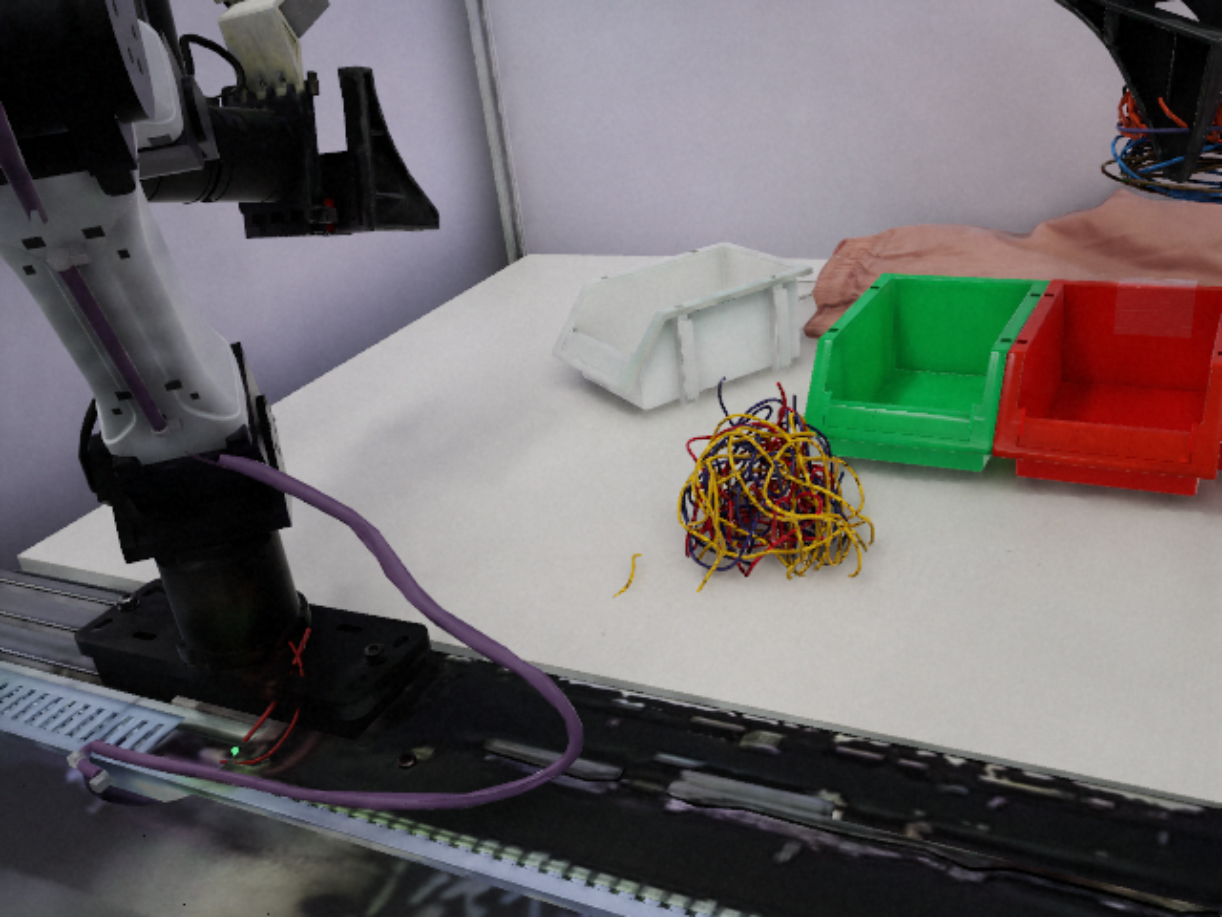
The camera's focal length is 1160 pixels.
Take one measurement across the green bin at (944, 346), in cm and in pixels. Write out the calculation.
Physical size: about 12.0 cm
Edge pixels: (815, 354), (1004, 375)
Size in pixels = sqrt((1004 - 815)^2 + (375 - 354)^2) = 190 px
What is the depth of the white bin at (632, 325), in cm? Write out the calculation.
Physical size: about 19.1 cm
Edge pixels: (567, 363), (797, 296)
Size in pixels = sqrt((797 - 567)^2 + (363 - 296)^2) = 240 px
Depth = focal length * physical size / size in pixels = 1160 * 19.1 / 240 = 92.3 cm
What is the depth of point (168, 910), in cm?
48.1
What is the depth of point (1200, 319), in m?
0.771
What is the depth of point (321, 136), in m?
1.081
